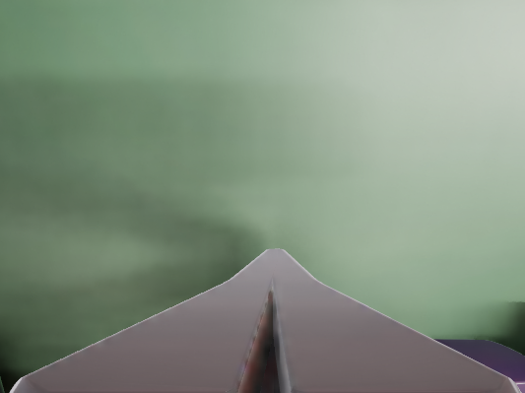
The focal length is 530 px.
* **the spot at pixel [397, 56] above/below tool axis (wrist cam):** 47 millimeters up.
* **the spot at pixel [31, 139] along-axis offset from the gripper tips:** 7 millimeters.
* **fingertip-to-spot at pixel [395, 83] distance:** 49 millimeters.
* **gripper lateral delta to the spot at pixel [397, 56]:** 25 millimeters to the right.
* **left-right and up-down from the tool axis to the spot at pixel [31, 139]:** 52 millimeters to the left, 29 millimeters up.
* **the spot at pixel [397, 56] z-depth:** 106 millimeters.
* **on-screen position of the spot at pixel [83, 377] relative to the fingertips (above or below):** Below.
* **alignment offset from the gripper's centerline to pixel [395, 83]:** 25 millimeters to the right, 41 millimeters up.
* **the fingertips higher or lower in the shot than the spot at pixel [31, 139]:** Lower.
